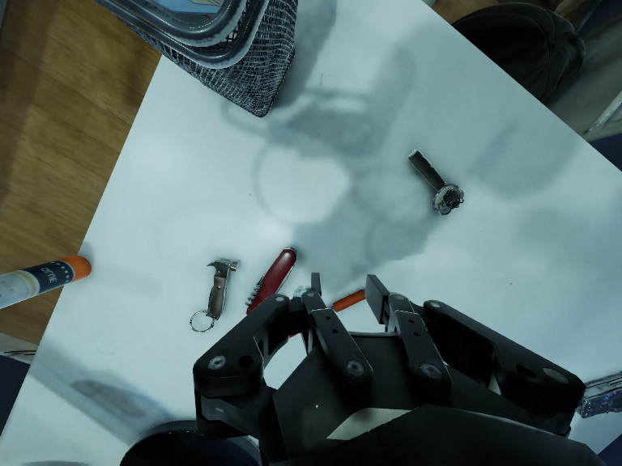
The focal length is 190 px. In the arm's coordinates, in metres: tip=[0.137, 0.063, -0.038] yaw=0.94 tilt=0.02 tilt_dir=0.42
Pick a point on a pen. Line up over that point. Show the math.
Pen: pixel (349, 300)
Where the gripper would land: (333, 261)
Gap right in the image ~ 0.019 m
Gap up in the image ~ -0.042 m
Image right, in the arm's axes = (cos(yaw), sin(yaw)) = (cos(0.94), sin(0.94)) = (0.590, 0.808)
Image up, in the arm's axes = (-sin(yaw), cos(yaw)) = (-0.808, 0.590)
Move = gap right * image right + gap up * image up = 0.019 * (0.590, 0.808) + (-0.042) * (-0.808, 0.590) = (0.045, -0.009) m
New position = tip + move = (0.137, 0.063) + (0.045, -0.009) = (0.182, 0.054) m
Distance to move = sqrt(0.045**2 + (-0.009)**2) = 0.046 m
Lined up before moving (within 0.02 m)? 0.046 >= 0.02, so no
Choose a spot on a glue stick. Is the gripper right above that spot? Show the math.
Glue stick: pixel (60, 270)
Where the gripper would land: (333, 261)
Gap right in the image ~ -0.271 m
Gap up in the image ~ -0.009 m
Image right, in the arm's axes = (cos(yaw), sin(yaw)) = (cos(0.94), sin(0.94)) = (0.590, 0.808)
Image up, in the arm's axes = (-sin(yaw), cos(yaw)) = (-0.808, 0.590)
Move = gap right * image right + gap up * image up = -0.271 * (0.590, 0.808) + (-0.009) * (-0.808, 0.590) = (-0.153, -0.224) m
New position = tip + move = (0.137, 0.063) + (-0.153, -0.224) = (-0.016, -0.161) m
Distance to move = sqrt((-0.153)**2 + (-0.224)**2) = 0.271 m
Lined up (within 0.02 m)? 0.271 >= 0.02, so no
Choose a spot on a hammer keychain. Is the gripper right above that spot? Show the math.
Hammer keychain: pixel (215, 295)
Where the gripper would land: (333, 261)
Gap right in the image ~ -0.129 m
Gap up in the image ~ -0.039 m
Image right, in the arm's axes = (cos(yaw), sin(yaw)) = (cos(0.94), sin(0.94)) = (0.590, 0.808)
Image up, in the arm's axes = (-sin(yaw), cos(yaw)) = (-0.808, 0.590)
Move = gap right * image right + gap up * image up = -0.129 * (0.590, 0.808) + (-0.039) * (-0.808, 0.590) = (-0.045, -0.127) m
New position = tip + move = (0.137, 0.063) + (-0.045, -0.127) = (0.092, -0.064) m
Distance to move = sqrt((-0.045)**2 + (-0.127)**2) = 0.135 m
Lined up (within 0.02 m)? 0.135 >= 0.02, so no
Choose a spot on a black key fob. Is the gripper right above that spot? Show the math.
Black key fob: pixel (443, 201)
Where the gripper would land: (333, 261)
Gap right in the image ~ 0.109 m
Gap up in the image ~ 0.073 m
Image right, in the arm's axes = (cos(yaw), sin(yaw)) = (cos(0.94), sin(0.94)) = (0.590, 0.808)
Image up, in the arm's axes = (-sin(yaw), cos(yaw)) = (-0.808, 0.590)
Move = gap right * image right + gap up * image up = 0.109 * (0.590, 0.808) + 0.073 * (-0.808, 0.590) = (0.005, 0.131) m
New position = tip + move = (0.137, 0.063) + (0.005, 0.131) = (0.142, 0.194) m
Distance to move = sqrt(0.005**2 + 0.131**2) = 0.131 m
Lined up (within 0.02 m)? 0.131 >= 0.02, so no
